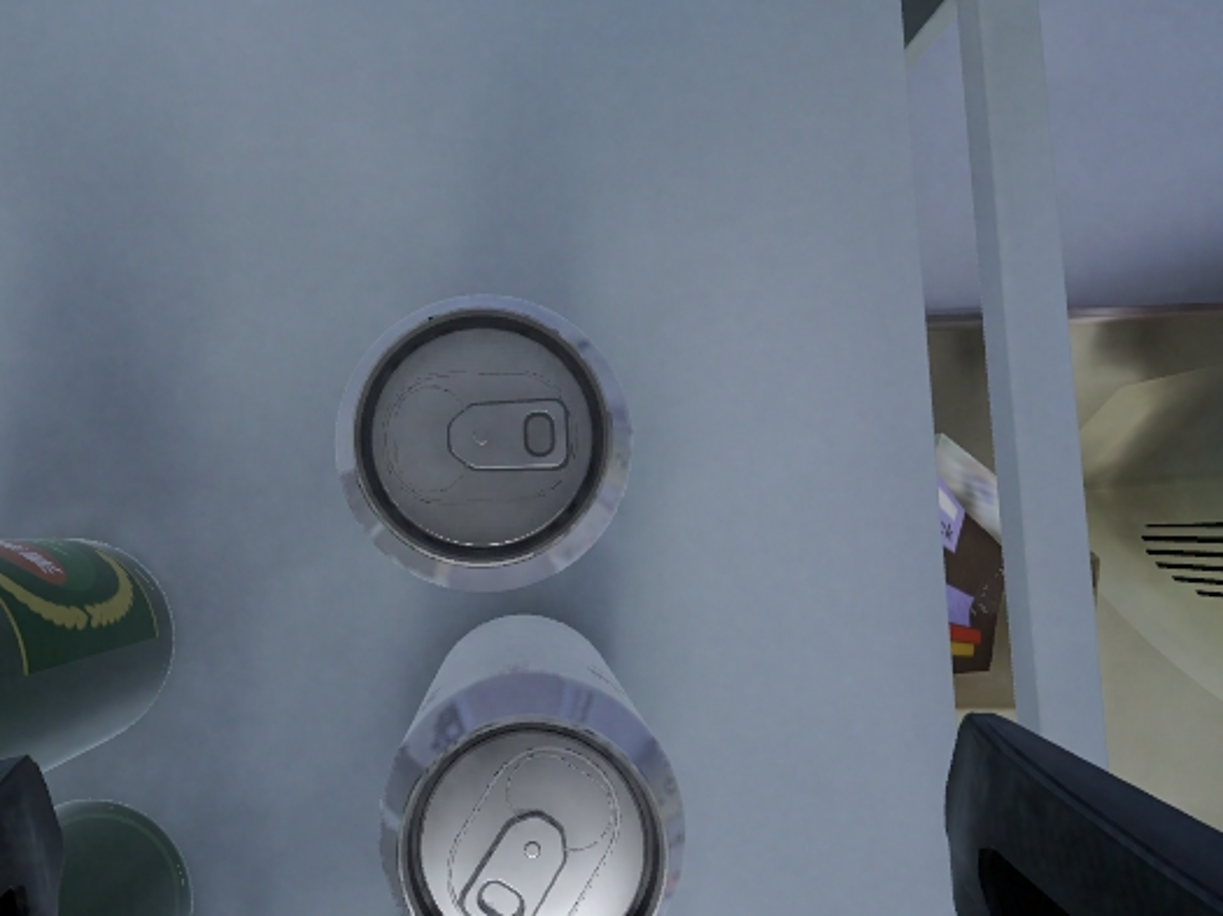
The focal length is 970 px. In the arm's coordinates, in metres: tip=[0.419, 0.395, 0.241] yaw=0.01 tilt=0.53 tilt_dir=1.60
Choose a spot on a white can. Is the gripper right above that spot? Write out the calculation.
White can: at (490, 499)
Going straight down, the gripper lands at: (507, 596)
Offset right in the picture ~ -0.001 m
Offset up in the picture ~ 0.032 m
Picture right, in the arm's axes = (cos(yaw), sin(yaw)) = (cos(0.01), sin(0.01)) = (1.000, 0.010)
Picture up, in the arm's axes = (-sin(yaw), cos(yaw)) = (-0.010, 1.000)
Move = offset right * picture right + offset up * picture up = -0.001 * (1.000, 0.010) + 0.032 * (-0.010, 1.000) = (-0.001, 0.032) m
New position = tip + move = (0.419, 0.395) + (-0.001, 0.032) = (0.418, 0.427) m
Distance to move = sqrt((-0.001)**2 + 0.032**2) = 0.032 m
Lined up (within 0.02 m)? 0.032 >= 0.02, so no
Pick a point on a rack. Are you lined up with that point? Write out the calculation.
Rack: at (1049, 572)
Going straight down, the gripper lands at: (507, 596)
Offset right in the picture ~ 0.182 m
Offset up in the picture ~ 0.001 m
Picture right, in the arm's axes = (cos(yaw), sin(yaw)) = (cos(0.01), sin(0.01)) = (1.000, 0.010)
Picture up, in the arm's axes = (-sin(yaw), cos(yaw)) = (-0.010, 1.000)
Move = offset right * picture right + offset up * picture up = 0.182 * (1.000, 0.010) + 0.001 * (-0.010, 1.000) = (0.182, 0.003) m
New position = tip + move = (0.419, 0.395) + (0.182, 0.003) = (0.601, 0.398) m
Distance to move = sqrt(0.182**2 + 0.003**2) = 0.182 m
Lined up (within 0.02 m)? 0.182 >= 0.02, so no
